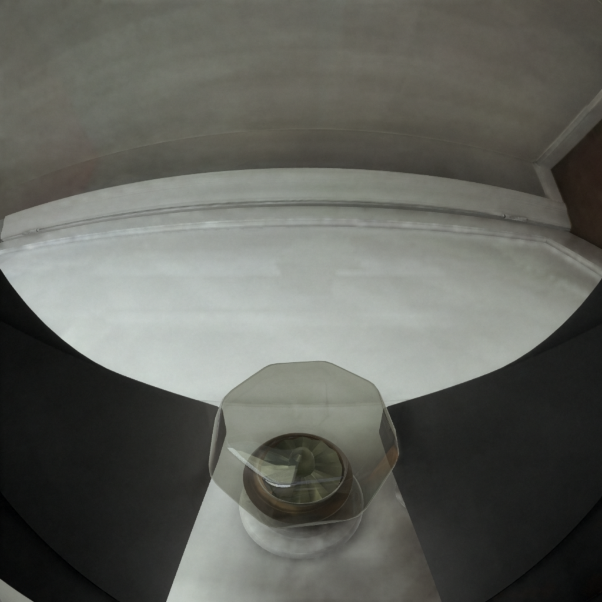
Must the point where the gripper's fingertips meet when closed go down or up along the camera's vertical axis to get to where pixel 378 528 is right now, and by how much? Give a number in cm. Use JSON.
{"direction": "down", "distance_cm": 5.3}

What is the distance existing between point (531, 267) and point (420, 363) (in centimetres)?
37.2

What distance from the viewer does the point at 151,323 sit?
25.6cm

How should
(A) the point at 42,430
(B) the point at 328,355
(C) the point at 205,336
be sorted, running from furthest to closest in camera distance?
(C) the point at 205,336 > (B) the point at 328,355 > (A) the point at 42,430

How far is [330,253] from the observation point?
1.380ft

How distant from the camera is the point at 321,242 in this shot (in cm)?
46.5

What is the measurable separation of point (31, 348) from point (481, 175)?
38.21 inches

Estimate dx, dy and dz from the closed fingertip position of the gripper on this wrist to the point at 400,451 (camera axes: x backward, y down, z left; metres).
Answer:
(0.021, 0.002, -0.029)

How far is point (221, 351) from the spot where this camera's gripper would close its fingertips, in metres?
0.142

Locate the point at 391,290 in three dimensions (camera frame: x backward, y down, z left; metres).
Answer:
(-0.313, -0.011, -0.099)

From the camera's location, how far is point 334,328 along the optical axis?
0.249 meters

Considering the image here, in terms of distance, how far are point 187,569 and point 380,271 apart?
1.149ft

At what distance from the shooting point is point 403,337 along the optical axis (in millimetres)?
235

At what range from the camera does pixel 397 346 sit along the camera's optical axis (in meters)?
0.224

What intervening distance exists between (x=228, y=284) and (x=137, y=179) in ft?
2.098

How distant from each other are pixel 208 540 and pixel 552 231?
3.286 feet

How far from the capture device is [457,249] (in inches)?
17.79

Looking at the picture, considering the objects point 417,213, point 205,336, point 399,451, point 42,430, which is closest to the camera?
point 42,430

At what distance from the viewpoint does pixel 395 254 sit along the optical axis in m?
0.417

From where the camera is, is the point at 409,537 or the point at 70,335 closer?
the point at 409,537

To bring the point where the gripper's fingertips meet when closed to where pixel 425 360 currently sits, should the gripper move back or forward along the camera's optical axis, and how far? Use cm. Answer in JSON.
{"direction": "forward", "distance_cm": 11.4}

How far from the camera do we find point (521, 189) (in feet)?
2.305

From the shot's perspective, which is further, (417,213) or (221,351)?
(417,213)

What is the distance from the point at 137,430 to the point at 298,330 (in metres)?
0.207

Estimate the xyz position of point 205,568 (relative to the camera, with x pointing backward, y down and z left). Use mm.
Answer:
(-75, 103, 37)

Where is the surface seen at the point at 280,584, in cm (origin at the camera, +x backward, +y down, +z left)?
(-7.2, 10.4, 0.7)

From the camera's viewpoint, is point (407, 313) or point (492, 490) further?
point (407, 313)
